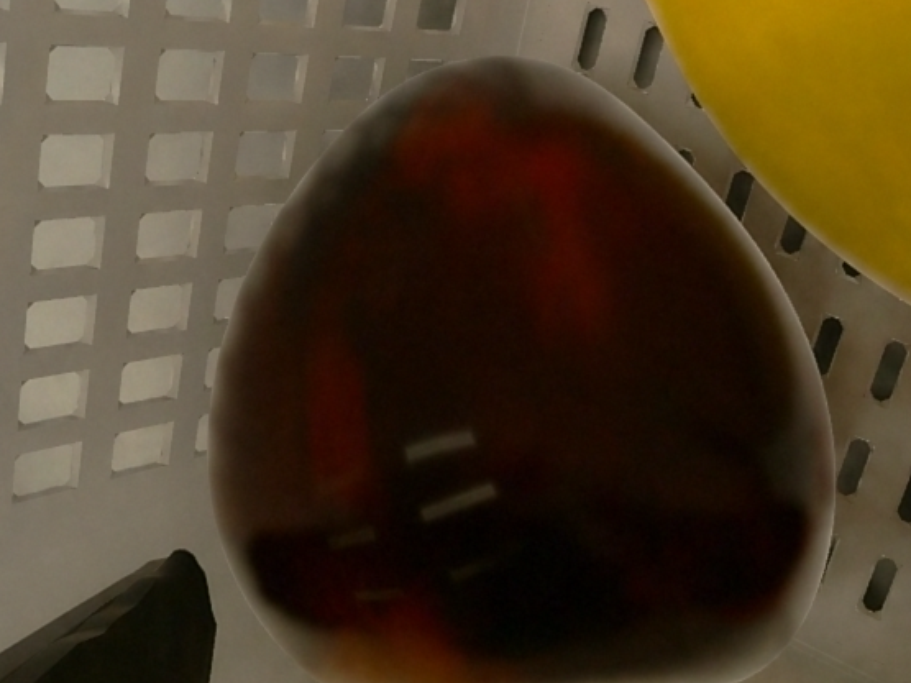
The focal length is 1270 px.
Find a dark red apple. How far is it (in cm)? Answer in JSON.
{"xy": [448, 330], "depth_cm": 13.0}
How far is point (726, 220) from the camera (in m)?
0.150
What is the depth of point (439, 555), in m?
0.127
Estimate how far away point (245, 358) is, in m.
0.145
